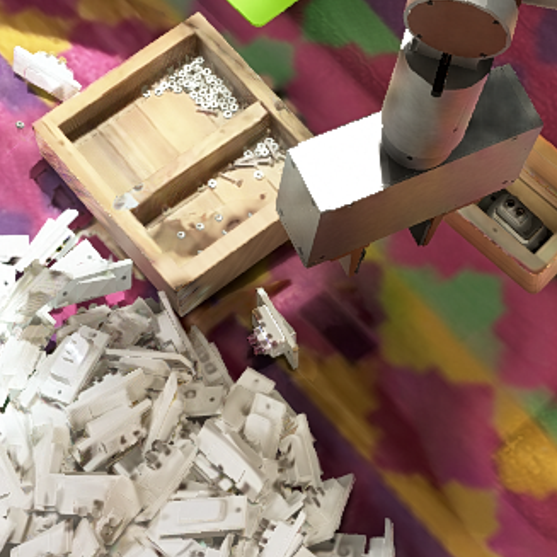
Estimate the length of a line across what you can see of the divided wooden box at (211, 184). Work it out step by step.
Real span: about 17.1 cm
Endpoints: (112, 69), (269, 252)
Apparent span = sqrt((269 - 112)^2 + (252 - 69)^2) = 241 px
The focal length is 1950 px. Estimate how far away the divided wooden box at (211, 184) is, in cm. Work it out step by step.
Distance = focal length * real span / apparent span = 1950 * 17.1 / 241 = 138.4 cm
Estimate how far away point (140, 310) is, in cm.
130.7
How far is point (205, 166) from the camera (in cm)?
134.4
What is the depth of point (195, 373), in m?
1.300
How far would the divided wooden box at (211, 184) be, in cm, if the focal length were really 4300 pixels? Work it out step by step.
Distance = focal length * real span / apparent span = 4300 * 17.1 / 241 = 305.1 cm
